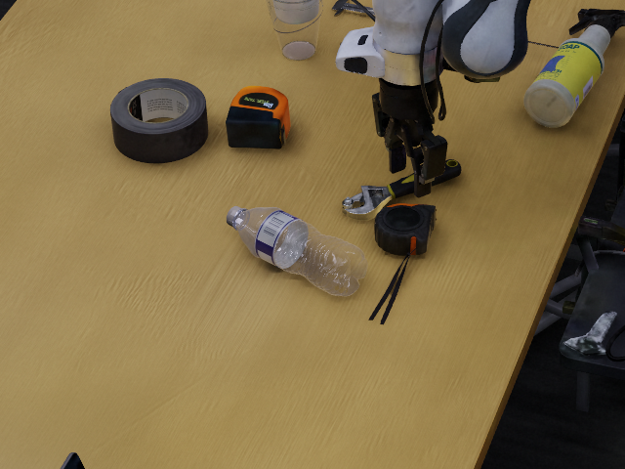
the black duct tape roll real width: 0.4 ft
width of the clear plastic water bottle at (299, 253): 0.2 ft
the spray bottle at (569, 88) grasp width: 0.2 ft
